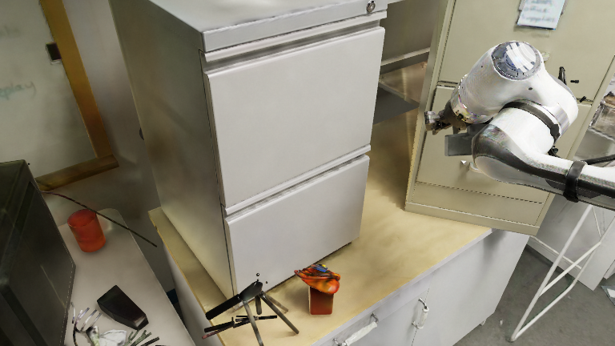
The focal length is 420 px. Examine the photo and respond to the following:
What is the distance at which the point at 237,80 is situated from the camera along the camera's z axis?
669 mm

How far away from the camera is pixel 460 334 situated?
1.79 metres

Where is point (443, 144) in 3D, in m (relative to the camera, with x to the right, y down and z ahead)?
(0.366, -0.077, 1.136)

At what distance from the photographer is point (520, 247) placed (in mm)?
1635

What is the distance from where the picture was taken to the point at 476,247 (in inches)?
52.81

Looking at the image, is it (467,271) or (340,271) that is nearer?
(340,271)

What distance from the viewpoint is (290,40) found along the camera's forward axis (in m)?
0.69

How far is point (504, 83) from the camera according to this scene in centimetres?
63.1

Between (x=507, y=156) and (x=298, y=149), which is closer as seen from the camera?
(x=507, y=156)

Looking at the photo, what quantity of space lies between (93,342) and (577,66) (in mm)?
1369

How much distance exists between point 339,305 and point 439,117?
51.2 centimetres

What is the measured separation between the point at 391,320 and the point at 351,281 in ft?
0.79

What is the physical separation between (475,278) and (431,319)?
22.2 cm

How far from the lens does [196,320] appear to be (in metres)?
1.32

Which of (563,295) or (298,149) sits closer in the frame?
(298,149)

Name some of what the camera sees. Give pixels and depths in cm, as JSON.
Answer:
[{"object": "black box", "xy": [129, 315], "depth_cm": 115.5}, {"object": "long black cylinder", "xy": [216, 311], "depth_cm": 81.3}, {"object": "red tumbler", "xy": [90, 223], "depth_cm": 133.0}]

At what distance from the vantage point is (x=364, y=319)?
43.87 inches

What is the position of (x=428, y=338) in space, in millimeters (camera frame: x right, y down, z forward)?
(446, 608, 1548)
